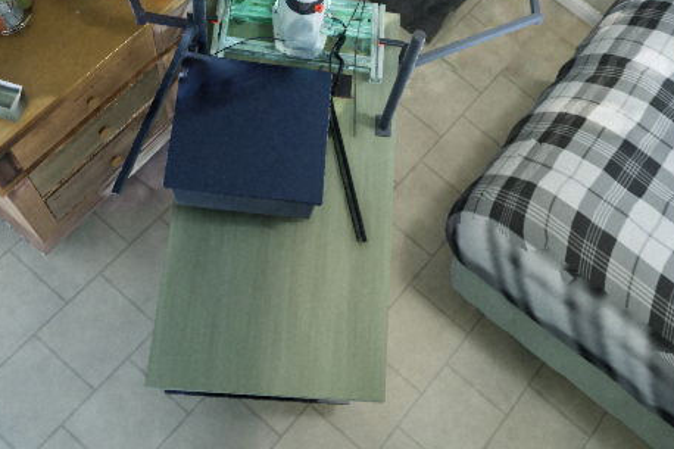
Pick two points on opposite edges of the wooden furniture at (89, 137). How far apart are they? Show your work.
Physical span ≈ 52.8 cm
Edge pixels: (35, 186), (160, 76)
Span in pixels = √((160 − 35)² + (186 − 76)²) = 167 px
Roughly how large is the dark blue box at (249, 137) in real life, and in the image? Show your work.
Physical span ≈ 40.2 cm
Edge pixels: (172, 126), (326, 148)
Span in pixels = √((326 − 172)² + (148 − 126)²) = 156 px
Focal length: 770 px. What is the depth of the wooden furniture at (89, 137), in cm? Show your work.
Depth = focal length × physical span / span in pixels = 770 × 52.8 / 167 = 243.4 cm
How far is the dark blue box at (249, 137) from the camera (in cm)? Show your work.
Depth = focal length × physical span / span in pixels = 770 × 40.2 / 156 = 198.4 cm
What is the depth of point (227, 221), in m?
2.11
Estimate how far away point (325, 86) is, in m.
2.12
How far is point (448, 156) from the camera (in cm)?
318.2
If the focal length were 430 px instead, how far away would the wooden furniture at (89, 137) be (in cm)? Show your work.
Depth = focal length × physical span / span in pixels = 430 × 52.8 / 167 = 136.0 cm
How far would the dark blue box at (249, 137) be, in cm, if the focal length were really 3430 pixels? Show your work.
Depth = focal length × physical span / span in pixels = 3430 × 40.2 / 156 = 883.9 cm
